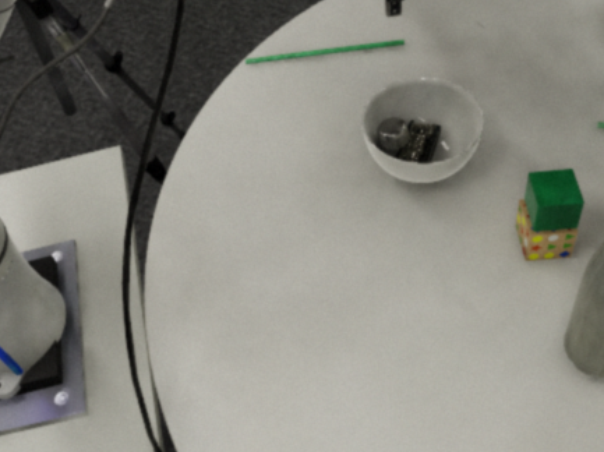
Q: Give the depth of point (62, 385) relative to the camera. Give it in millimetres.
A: 952
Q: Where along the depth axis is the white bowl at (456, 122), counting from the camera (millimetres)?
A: 1102
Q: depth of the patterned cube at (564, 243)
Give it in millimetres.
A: 978
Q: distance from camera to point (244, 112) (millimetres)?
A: 1197
